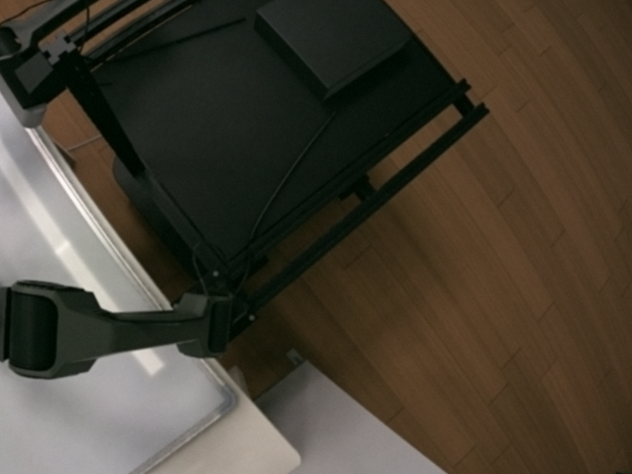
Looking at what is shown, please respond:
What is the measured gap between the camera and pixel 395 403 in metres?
1.647

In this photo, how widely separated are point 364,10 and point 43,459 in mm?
1172

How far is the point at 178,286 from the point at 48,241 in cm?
79.2

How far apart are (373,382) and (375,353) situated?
119mm

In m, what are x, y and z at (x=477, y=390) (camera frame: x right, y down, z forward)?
(0.731, 0.670, 1.744)

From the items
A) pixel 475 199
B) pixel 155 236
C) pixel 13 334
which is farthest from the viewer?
pixel 475 199

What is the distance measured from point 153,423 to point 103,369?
143 millimetres

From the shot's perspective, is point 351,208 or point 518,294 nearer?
point 351,208

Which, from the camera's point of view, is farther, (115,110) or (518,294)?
(518,294)

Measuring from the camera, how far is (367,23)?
85.3 centimetres

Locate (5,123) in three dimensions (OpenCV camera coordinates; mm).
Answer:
(-644, -249, 720)

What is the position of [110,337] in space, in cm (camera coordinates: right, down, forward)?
(-20.6, 10.1, 39.2)

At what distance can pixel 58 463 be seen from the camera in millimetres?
678

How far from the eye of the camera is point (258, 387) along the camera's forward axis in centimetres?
152.8

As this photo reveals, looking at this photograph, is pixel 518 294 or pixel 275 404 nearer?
pixel 275 404

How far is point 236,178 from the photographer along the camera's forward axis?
32.44 inches

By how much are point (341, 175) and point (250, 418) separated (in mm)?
514

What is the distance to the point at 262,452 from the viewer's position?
0.791 m

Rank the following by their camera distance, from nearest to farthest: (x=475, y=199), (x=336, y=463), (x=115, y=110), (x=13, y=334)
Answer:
(x=13, y=334) < (x=336, y=463) < (x=115, y=110) < (x=475, y=199)

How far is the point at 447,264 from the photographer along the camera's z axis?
69.20 inches

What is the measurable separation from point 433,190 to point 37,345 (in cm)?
165.0

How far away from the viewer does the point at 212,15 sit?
847mm

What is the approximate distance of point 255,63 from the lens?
858 millimetres
